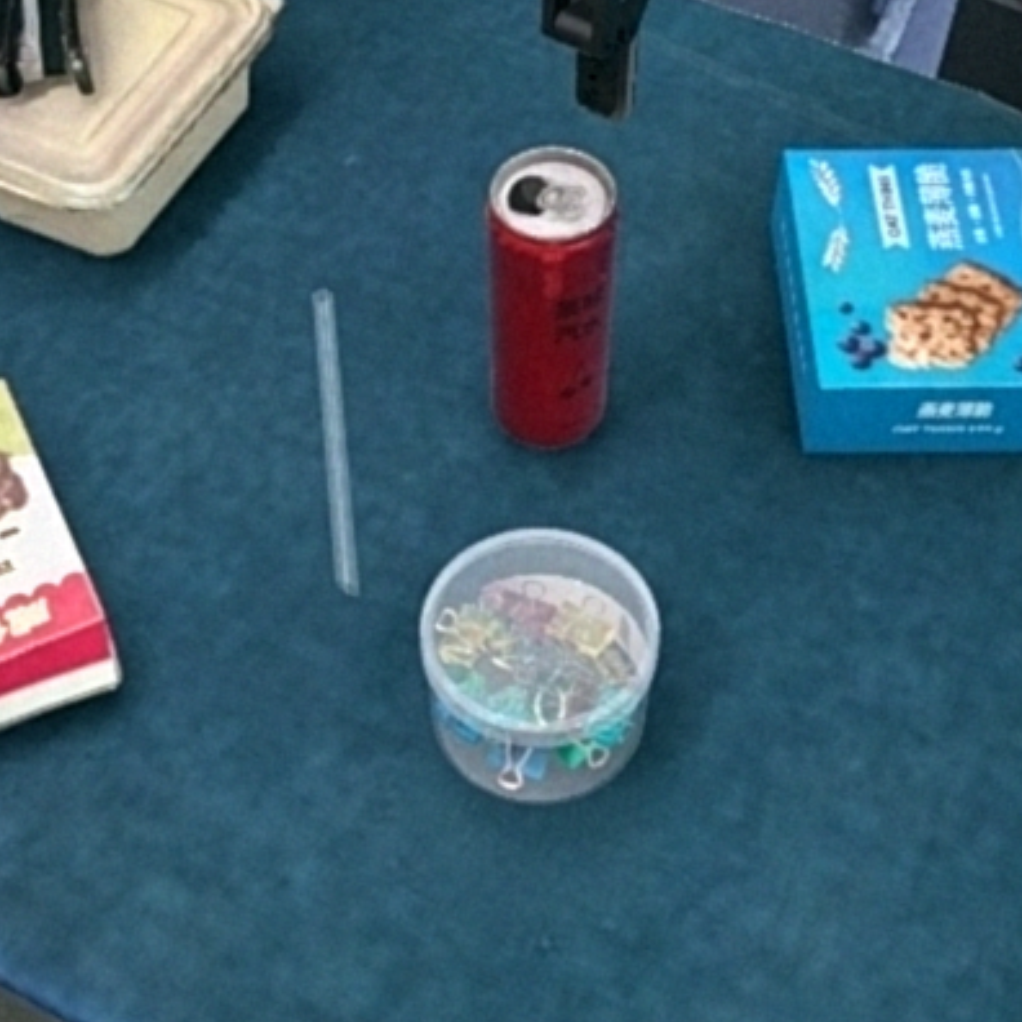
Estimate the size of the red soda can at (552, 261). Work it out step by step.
Real span ≈ 14.7 cm
Endpoints: (552, 147), (552, 448)
Span in pixels = 448 − 147 = 301 px
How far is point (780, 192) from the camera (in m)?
0.826
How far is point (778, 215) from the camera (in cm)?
83.5
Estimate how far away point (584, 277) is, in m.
0.673
